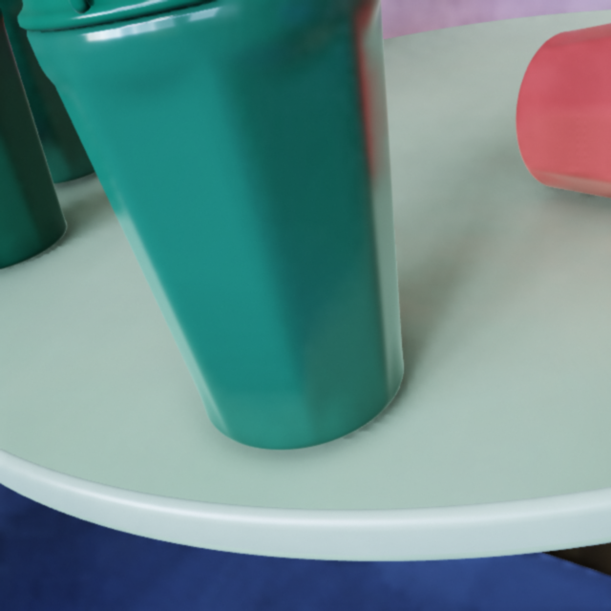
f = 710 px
The camera sees the green tumbler at [264, 158] at a depth of 155 millimeters.
Looking at the spot at [5, 504] and the spot at [477, 539], the one further back is the spot at [5, 504].
As the crow flies, the spot at [5, 504] to the green tumbler at [264, 158] is 426 millimeters.
Between the spot at [559, 591] and the spot at [312, 295], the one that lies farther from the camera is the spot at [559, 591].
The spot at [134, 286] sits 327 millimeters from the camera.
Along the camera's viewing axis, the spot at [372, 347] is 197 millimeters out.
A straight line from the spot at [134, 286] to the spot at [359, 249] would be 174 millimeters long.
